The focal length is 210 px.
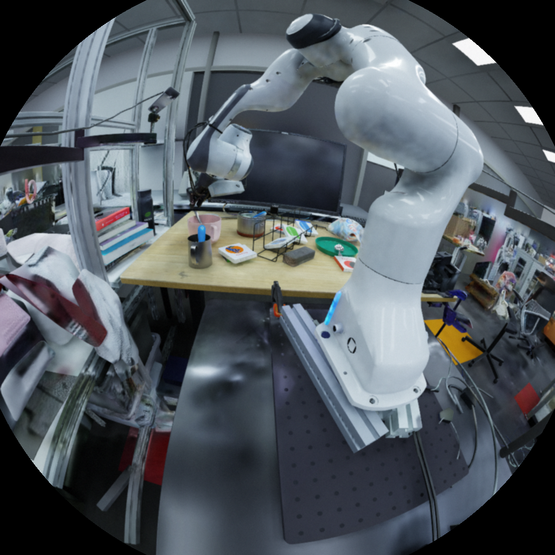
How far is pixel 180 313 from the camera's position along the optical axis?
1.328 meters

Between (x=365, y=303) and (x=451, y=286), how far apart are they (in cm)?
69.0

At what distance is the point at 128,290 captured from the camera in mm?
1567

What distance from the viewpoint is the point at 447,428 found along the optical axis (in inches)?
8.41

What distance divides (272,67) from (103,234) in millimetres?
772

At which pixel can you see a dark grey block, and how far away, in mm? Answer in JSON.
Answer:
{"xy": [303, 254], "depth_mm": 692}

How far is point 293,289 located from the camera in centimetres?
55.9

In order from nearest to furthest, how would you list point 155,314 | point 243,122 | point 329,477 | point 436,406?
point 329,477
point 436,406
point 155,314
point 243,122

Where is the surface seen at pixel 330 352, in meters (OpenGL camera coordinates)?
(0.080, -0.111, -0.296)

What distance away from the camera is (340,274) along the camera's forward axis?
669 millimetres

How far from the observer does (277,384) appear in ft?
1.019

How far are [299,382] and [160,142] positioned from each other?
2.612m

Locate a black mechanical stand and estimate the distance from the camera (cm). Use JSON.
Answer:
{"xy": [443, 259], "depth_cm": 59.9}

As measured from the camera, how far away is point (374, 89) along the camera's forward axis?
0.120 meters

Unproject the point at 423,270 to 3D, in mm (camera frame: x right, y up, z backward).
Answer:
(184, 9, -224)

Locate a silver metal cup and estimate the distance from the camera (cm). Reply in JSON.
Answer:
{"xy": [194, 248], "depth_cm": 52.9}

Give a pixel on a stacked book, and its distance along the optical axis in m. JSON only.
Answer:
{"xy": [106, 245], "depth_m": 0.591}

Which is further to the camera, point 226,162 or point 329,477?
point 226,162

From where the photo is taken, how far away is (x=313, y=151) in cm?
99.7

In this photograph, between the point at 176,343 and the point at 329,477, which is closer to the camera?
the point at 329,477

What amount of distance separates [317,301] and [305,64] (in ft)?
5.551
